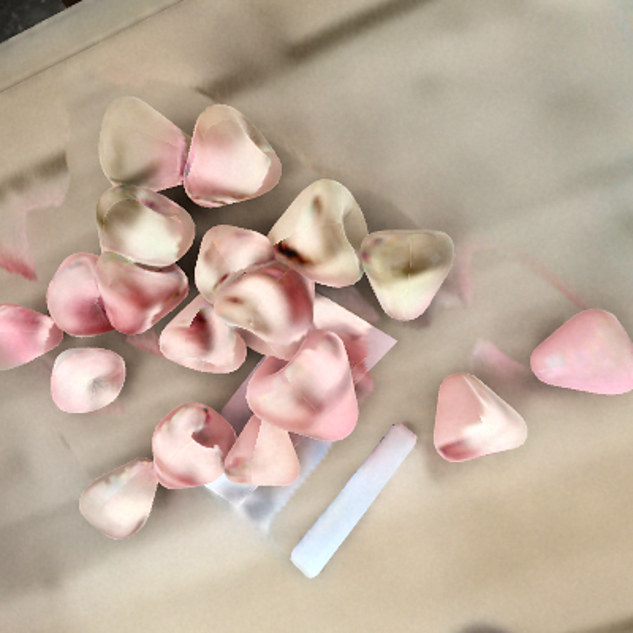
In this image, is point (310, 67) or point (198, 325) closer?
point (198, 325)

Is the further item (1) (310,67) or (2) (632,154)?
(1) (310,67)

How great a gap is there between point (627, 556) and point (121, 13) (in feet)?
1.16

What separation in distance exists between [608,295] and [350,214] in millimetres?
114

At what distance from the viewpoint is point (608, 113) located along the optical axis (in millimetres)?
166

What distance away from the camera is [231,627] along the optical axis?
0.563 feet

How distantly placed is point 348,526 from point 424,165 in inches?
6.53

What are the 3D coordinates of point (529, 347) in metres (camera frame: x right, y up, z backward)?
(0.091, -0.012, -0.163)

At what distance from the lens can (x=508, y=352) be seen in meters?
0.16

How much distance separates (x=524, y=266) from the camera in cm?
16.6

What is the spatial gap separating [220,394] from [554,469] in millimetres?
148

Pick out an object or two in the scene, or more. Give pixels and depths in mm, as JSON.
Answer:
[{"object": "fruit", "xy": [266, 461], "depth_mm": 147}]

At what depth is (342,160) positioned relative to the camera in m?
0.18

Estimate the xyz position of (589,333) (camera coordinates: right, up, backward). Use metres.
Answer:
(0.097, -0.005, -0.135)

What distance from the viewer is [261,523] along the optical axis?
17.3cm

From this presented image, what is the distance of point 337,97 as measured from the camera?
185 mm

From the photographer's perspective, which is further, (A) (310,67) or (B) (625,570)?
(A) (310,67)

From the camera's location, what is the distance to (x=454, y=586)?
6.29 inches
